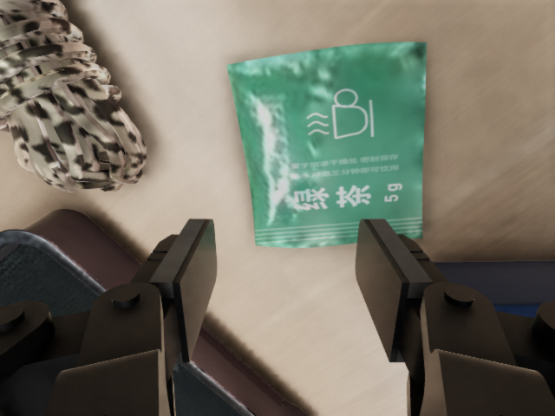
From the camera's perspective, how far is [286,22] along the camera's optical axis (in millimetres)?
150

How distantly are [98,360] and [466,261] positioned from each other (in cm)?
19.6

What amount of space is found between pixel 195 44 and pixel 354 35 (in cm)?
7.0

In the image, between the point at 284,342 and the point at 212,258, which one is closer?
the point at 212,258

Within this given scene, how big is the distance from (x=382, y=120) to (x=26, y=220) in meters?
0.19

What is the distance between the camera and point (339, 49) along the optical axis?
0.504 feet

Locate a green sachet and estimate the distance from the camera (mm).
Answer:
[359, 143], 163 mm

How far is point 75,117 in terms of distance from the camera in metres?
0.13

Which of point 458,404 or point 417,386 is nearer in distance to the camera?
point 458,404

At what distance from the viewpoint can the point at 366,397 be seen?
238mm

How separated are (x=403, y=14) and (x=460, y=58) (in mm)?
33

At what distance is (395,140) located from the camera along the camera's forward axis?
16.3 centimetres

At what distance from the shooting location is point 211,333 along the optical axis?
8.39 inches

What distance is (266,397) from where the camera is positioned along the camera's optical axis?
0.22 m

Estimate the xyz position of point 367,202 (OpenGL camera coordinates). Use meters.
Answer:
(0.046, 0.003, -0.175)

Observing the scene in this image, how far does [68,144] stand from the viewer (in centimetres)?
13.5

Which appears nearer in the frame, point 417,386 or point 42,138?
point 417,386

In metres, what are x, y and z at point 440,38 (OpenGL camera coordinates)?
(0.072, 0.075, -0.153)
